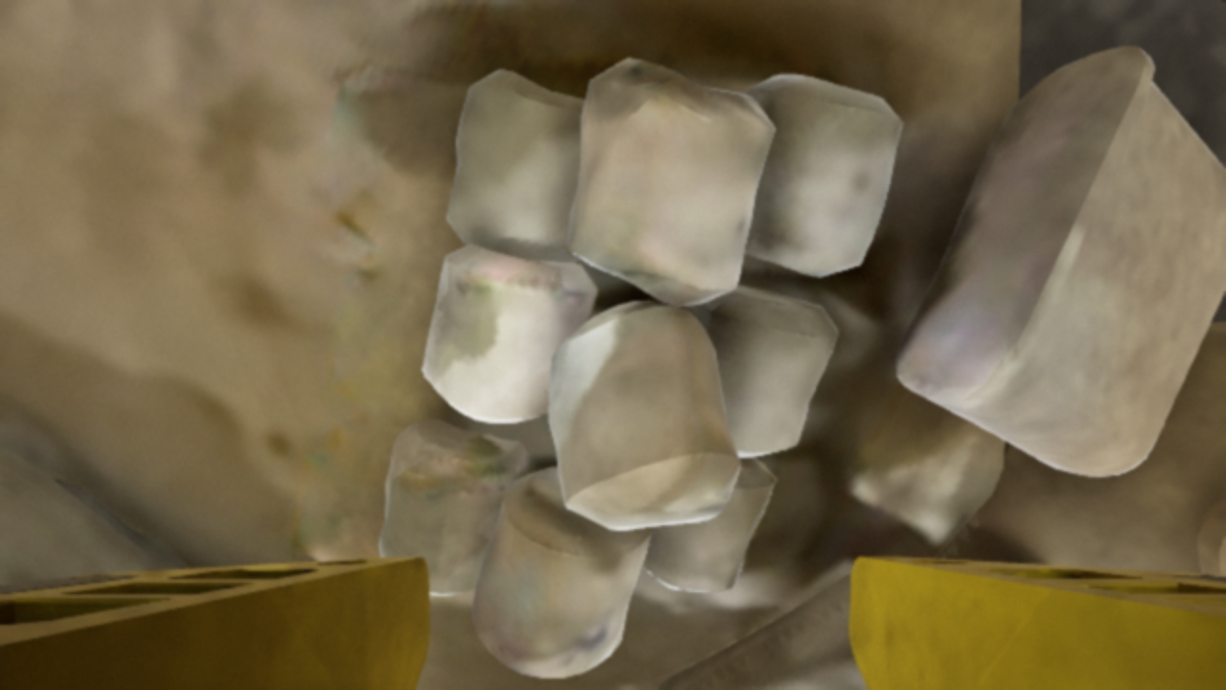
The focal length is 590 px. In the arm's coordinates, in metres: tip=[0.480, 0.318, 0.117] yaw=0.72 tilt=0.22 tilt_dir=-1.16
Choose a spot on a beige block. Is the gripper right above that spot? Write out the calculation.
Beige block: at (1133, 242)
Going straight down, the gripper lands at: (643, 481)
Error right in the picture ≈ 0.108 m
Error up in the picture ≈ 0.043 m
Picture right, in the arm's axes = (cos(yaw), sin(yaw)) = (cos(0.72), sin(0.72)) = (0.752, 0.659)
Picture up, in the arm's axes = (-sin(yaw), cos(yaw)) = (-0.659, 0.752)
Move = error right × picture right + error up × picture up = 0.108 × (0.752, 0.659) + 0.043 × (-0.659, 0.752) = (0.053, 0.104) m
New position = tip + move = (0.480, 0.318) + (0.053, 0.104) = (0.533, 0.422) m
Length of the move = √(0.053² + 0.104²) = 0.117 m
Lined up (within 0.02 m)? 0.117 ≥ 0.02, so no
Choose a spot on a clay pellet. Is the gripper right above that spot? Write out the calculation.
Clay pellet: at (654, 413)
Going straight down, the gripper lands at: (643, 481)
Error right in the picture ≈ 0.001 m
Error up in the picture ≈ 0.012 m
Picture right, in the arm's axes = (cos(yaw), sin(yaw)) = (cos(0.72), sin(0.72)) = (0.752, 0.659)
Picture up, in the arm's axes = (-sin(yaw), cos(yaw)) = (-0.659, 0.752)
Move = error right × picture right + error up × picture up = 0.001 × (0.752, 0.659) + 0.012 × (-0.659, 0.752) = (-0.007, 0.010) m
New position = tip + move = (0.480, 0.318) + (-0.007, 0.010) = (0.473, 0.328) m
Length of the move = √((-0.007)² + 0.010²) = 0.012 m
Lined up (within 0.02 m)? 0.012 < 0.02, so yes
